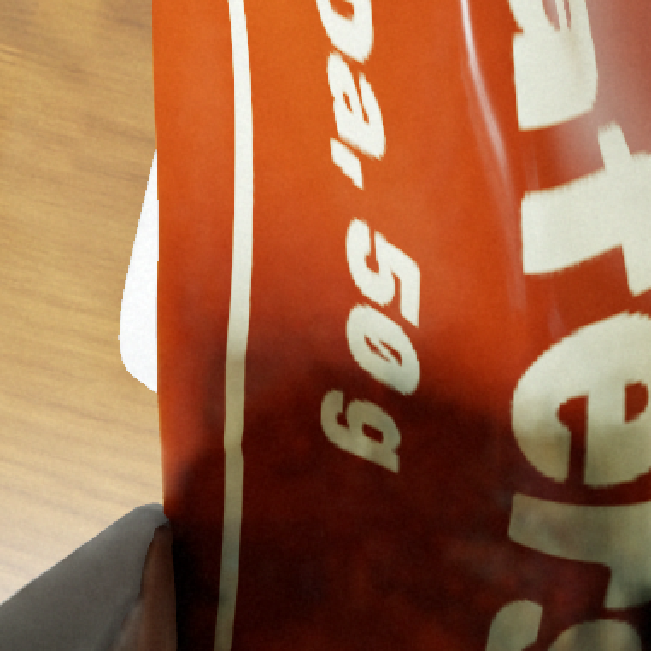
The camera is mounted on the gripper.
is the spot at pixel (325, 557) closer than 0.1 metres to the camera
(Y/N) Y
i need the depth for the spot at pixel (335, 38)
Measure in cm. 4.8 centimetres
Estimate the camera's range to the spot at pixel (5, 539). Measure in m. 0.243 metres
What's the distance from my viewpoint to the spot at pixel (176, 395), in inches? 2.8 inches
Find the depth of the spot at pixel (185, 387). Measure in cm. 6.9 centimetres
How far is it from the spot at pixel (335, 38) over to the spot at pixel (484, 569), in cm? 3.6 centimetres
